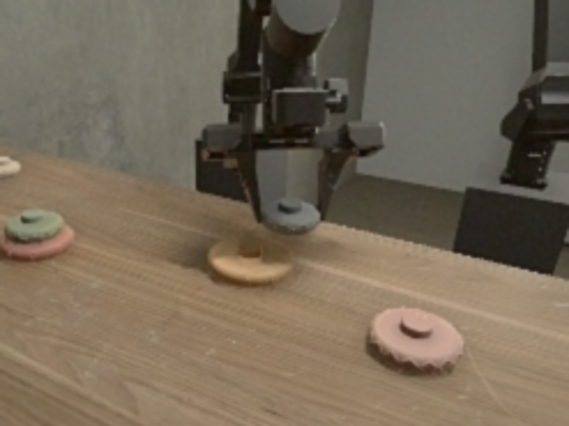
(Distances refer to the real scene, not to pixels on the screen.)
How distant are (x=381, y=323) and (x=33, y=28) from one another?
1062 millimetres

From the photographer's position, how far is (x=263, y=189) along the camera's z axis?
40.86 inches

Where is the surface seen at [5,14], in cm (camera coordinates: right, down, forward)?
(-59.9, -42.2, 106.2)

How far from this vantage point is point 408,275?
57.8cm

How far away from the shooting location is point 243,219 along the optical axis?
0.686 meters

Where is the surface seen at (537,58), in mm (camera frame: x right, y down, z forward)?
(348, -215, 808)

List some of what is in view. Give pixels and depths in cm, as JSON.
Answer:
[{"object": "gray blue disk", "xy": [302, 224], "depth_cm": 52.9}, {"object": "large orange disk", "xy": [222, 263], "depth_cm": 54.2}, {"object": "pink disk", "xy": [427, 339], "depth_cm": 44.7}, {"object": "green disk", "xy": [40, 231], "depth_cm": 55.3}]

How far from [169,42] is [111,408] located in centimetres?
138.4

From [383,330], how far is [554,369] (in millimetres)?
136

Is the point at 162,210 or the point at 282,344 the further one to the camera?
the point at 162,210

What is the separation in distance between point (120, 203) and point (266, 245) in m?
0.253

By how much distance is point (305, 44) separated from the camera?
49.2 centimetres

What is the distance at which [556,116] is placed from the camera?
78.1cm

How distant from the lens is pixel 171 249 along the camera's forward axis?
0.600 meters

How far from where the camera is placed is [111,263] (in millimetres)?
562

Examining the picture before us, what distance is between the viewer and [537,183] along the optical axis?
83.2 cm
